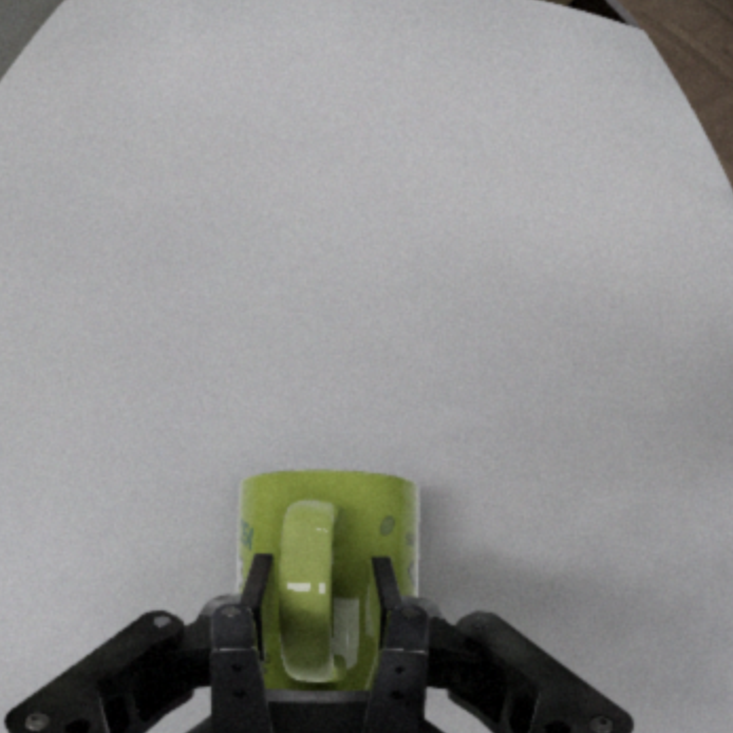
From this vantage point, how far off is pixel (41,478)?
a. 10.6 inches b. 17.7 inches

a

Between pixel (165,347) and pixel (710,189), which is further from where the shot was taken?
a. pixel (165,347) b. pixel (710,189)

b

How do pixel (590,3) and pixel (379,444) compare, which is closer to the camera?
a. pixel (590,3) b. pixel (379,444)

b

